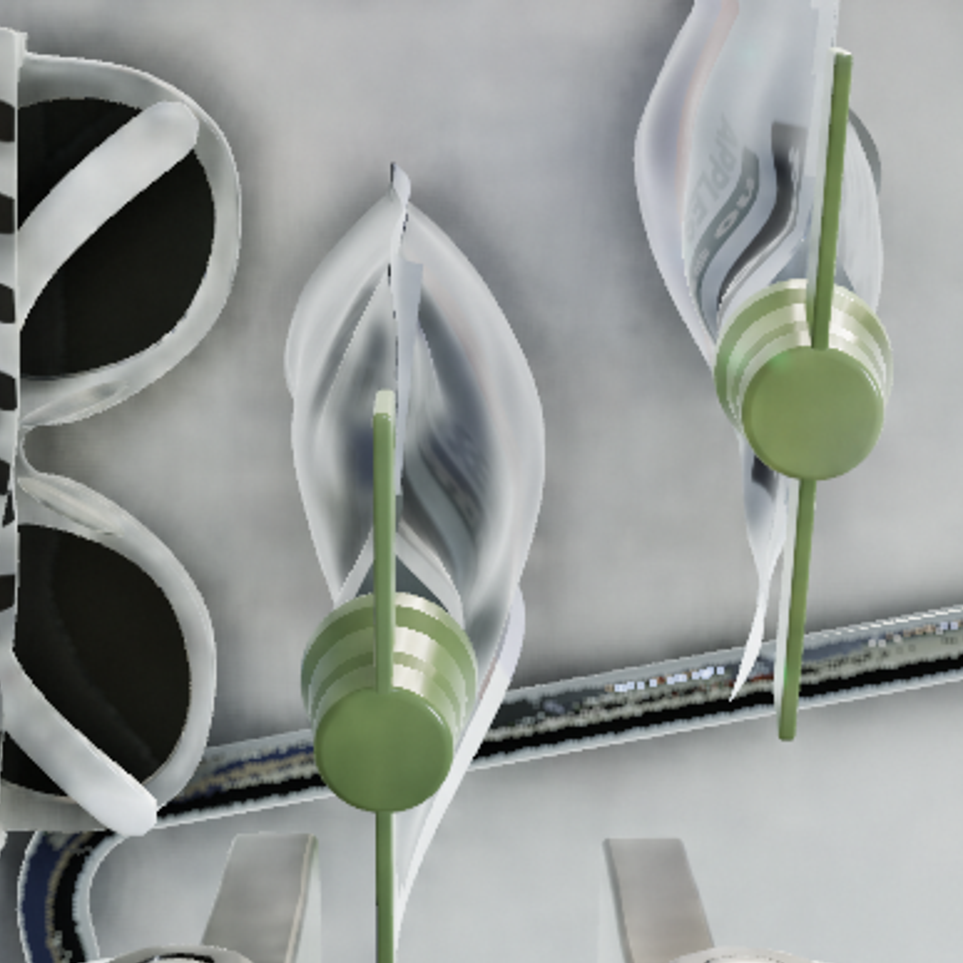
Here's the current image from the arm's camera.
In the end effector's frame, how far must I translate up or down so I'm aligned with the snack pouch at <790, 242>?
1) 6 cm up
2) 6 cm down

1

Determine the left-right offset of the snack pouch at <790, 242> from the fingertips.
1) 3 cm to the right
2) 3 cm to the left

1

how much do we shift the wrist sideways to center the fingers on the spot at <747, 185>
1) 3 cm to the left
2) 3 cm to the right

2

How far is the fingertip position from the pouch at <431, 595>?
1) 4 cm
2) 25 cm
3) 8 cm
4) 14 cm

1

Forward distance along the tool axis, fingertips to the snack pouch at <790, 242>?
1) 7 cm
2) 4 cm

2

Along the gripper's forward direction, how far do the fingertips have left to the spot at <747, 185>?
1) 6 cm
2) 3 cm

1

